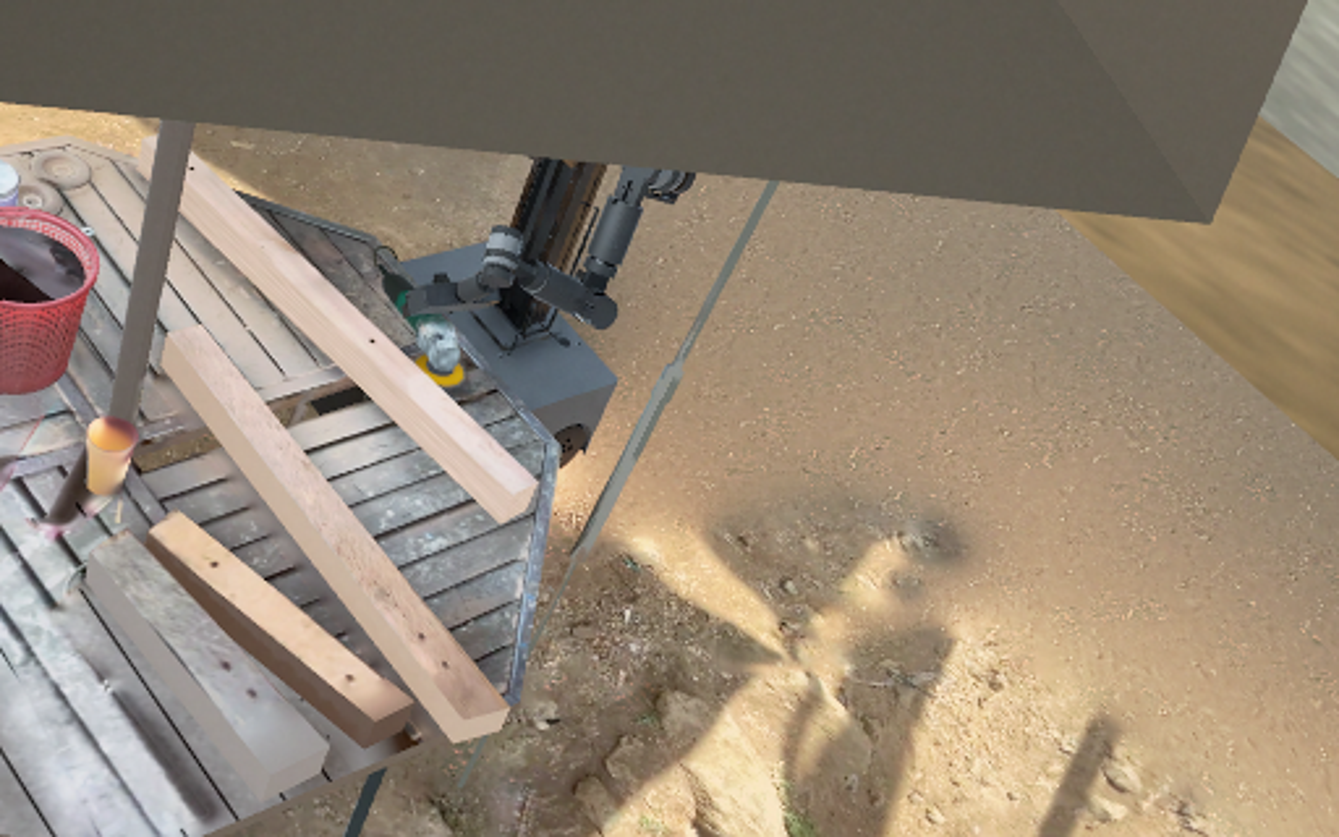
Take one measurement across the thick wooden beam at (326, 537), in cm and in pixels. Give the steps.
True span ≈ 10.4 cm
Edge pixels: (306, 554), (354, 515)
Span in the image = √((354 - 306)² + (554 - 515)²) = 62 px
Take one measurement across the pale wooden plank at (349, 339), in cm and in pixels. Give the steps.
True span ≈ 10.1 cm
Edge pixels: (331, 358), (368, 320)
Span in the image = √((368 - 331)² + (358 - 320)²) = 53 px
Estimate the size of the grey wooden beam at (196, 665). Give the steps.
True span ≈ 49.6 cm
Edge pixels: (91, 552), (303, 781)
Span in the image = √((303 - 91)² + (781 - 552)²) = 312 px
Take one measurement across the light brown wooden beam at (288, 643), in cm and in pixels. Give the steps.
True span ≈ 51.3 cm
Edge pixels: (149, 531), (398, 732)
Span in the image = √((398 - 149)² + (732 - 531)²) = 320 px
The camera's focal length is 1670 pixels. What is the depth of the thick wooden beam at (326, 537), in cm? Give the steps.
Distance = focal length × true span / span in the image = 1670 × 10.4 / 62 = 280.1 cm
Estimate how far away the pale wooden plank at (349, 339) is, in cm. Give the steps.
Distance = focal length × true span / span in the image = 1670 × 10.1 / 53 = 318.2 cm
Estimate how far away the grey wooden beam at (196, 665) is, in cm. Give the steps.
Distance = focal length × true span / span in the image = 1670 × 49.6 / 312 = 265.5 cm
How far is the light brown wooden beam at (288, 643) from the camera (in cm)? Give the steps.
Distance = focal length × true span / span in the image = 1670 × 51.3 / 320 = 267.7 cm
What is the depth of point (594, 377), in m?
4.040
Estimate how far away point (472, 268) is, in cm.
417.2
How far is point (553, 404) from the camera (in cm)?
392.6
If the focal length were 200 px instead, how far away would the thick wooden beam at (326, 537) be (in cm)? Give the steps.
Distance = focal length × true span / span in the image = 200 × 10.4 / 62 = 33.5 cm
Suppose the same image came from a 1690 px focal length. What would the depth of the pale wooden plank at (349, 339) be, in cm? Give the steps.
Distance = focal length × true span / span in the image = 1690 × 10.1 / 53 = 322.1 cm
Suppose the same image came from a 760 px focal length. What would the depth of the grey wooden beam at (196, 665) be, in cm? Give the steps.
Distance = focal length × true span / span in the image = 760 × 49.6 / 312 = 120.8 cm
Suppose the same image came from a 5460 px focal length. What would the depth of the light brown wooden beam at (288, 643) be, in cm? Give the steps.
Distance = focal length × true span / span in the image = 5460 × 51.3 / 320 = 875.3 cm
